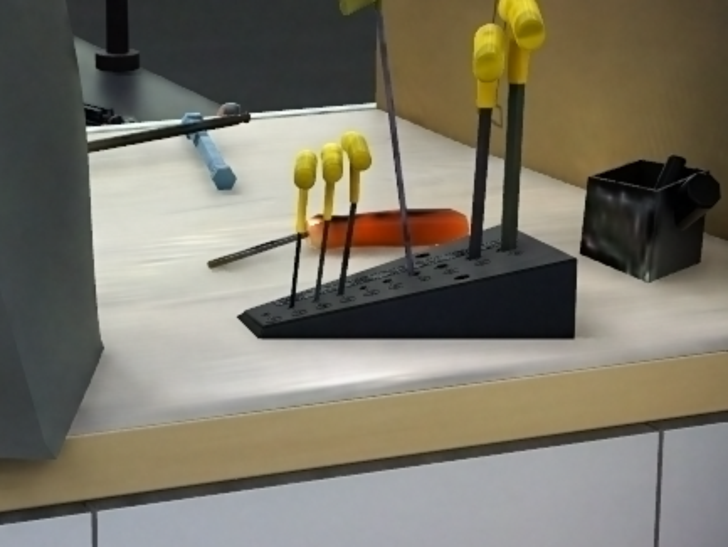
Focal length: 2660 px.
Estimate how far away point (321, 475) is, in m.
1.594
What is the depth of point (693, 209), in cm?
183.3
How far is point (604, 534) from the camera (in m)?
1.679
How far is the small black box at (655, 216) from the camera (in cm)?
188.1
